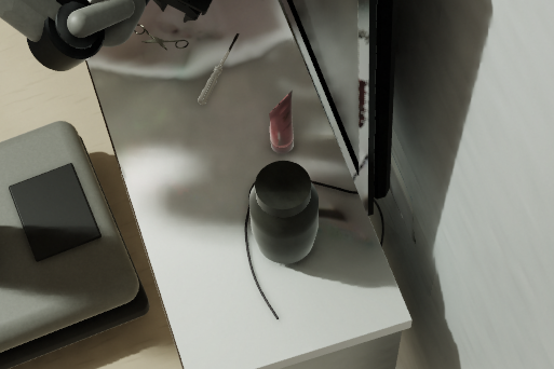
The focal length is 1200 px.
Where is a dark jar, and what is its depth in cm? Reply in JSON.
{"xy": [292, 220], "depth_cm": 176.2}
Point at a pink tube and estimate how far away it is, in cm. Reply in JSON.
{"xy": [283, 115], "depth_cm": 189.5}
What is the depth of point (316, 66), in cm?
186.3
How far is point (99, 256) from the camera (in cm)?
253.3
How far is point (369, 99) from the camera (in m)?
1.51
